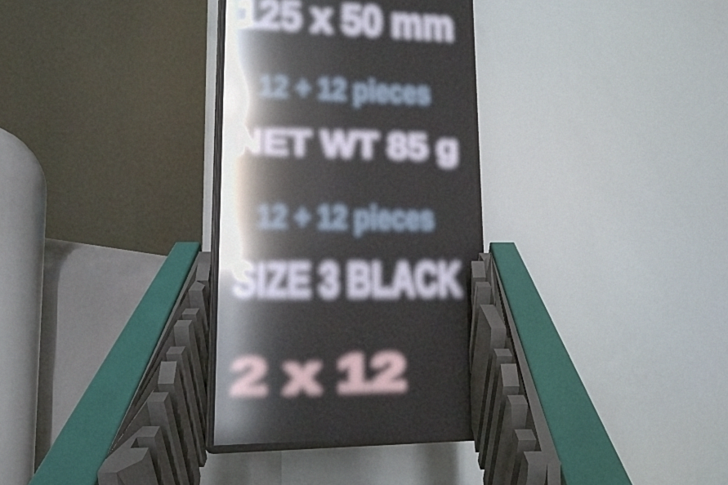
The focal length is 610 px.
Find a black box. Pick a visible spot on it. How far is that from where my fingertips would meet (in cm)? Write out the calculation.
Where the fingertips would meet: at (346, 302), depth ≈ 10.7 cm
Black box: at (329, 97), depth ≈ 10.2 cm
Ahead = object depth - fingertip depth = 10.2 - 10.7 = -0.5 cm
Right of the fingertips ≈ -0.3 cm
Down from the fingertips ≈ -3.5 cm
Straight-line distance = √(ahead² + right² + down²) = √((-0.5)² + (-0.3)² + (-3.5)²) = 3.5 cm
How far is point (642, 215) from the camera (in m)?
0.172
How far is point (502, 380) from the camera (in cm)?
7.6
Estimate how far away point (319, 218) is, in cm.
9.9
